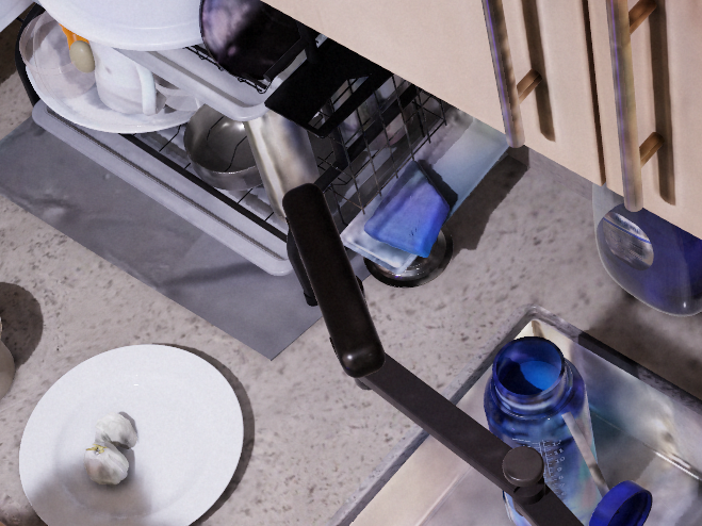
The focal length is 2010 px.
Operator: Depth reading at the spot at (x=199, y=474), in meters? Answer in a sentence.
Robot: In this image, the depth of the spot at (x=199, y=474) is roughly 1.91 m.
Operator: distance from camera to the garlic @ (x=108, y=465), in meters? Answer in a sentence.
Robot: From where the picture was taken, the garlic @ (x=108, y=465) is about 1.90 m away.
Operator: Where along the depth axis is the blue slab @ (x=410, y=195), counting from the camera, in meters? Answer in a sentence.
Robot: From the lens, the blue slab @ (x=410, y=195) is about 1.95 m away.
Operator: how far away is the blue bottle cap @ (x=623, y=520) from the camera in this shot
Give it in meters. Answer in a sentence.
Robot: The camera depth at the blue bottle cap @ (x=623, y=520) is 1.85 m.
